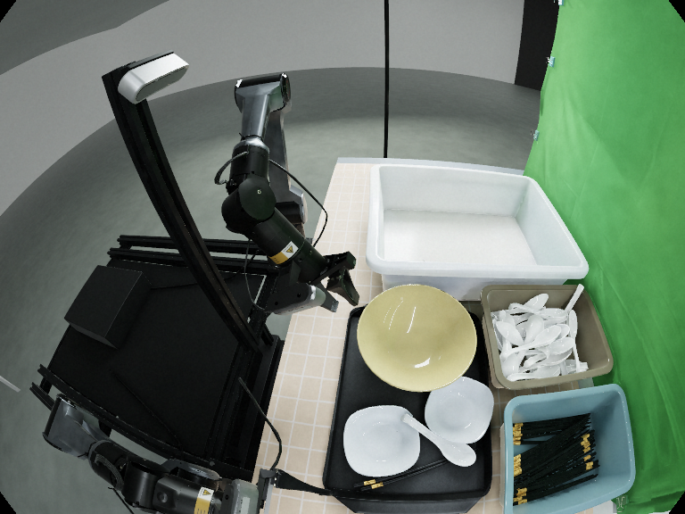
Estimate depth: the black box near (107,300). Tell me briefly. Roughly 62.7 cm from the viewpoint.
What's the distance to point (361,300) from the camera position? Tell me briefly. Looks like 64.0 cm.
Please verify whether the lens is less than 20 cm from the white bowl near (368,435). No.
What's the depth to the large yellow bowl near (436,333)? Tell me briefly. The large yellow bowl near (436,333) sits about 53.9 cm away.
